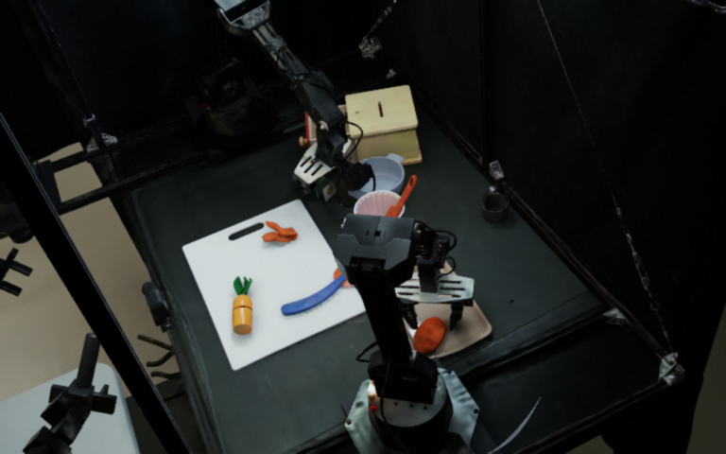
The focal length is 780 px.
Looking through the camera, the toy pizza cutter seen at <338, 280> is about 1.52 metres away.
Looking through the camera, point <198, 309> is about 1.54 metres away.
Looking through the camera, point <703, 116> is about 1.01 metres away.
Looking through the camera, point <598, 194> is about 1.33 metres away.
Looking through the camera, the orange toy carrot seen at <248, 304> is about 1.48 metres away.
